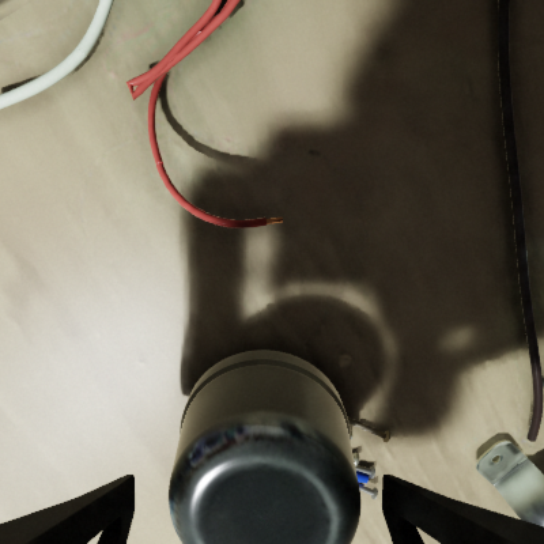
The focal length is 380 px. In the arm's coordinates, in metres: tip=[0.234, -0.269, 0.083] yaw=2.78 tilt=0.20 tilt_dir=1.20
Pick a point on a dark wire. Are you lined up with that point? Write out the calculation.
Dark wire: pixel (537, 411)
Where the gripper would land: (255, 423)
Gap right in the picture ≈ 0.124 m
Gap up in the picture ≈ 0.013 m
Picture right, in the arm's axes = (cos(yaw), sin(yaw)) = (cos(2.78), sin(2.78)) = (-0.935, 0.354)
Picture up, in the arm's axes = (-sin(yaw), cos(yaw)) = (-0.354, -0.935)
Move = gap right · picture right + gap up · picture up = 0.124 · (-0.935, 0.354) + 0.013 · (-0.354, -0.935) = (-0.121, 0.032) m
New position = tip + move = (0.234, -0.269) + (-0.121, 0.032) = (0.113, -0.237) m
Length of the move = √((-0.121)² + 0.032²) = 0.125 m
Lined up (within 0.02 m)? 0.125 ≥ 0.02, so no
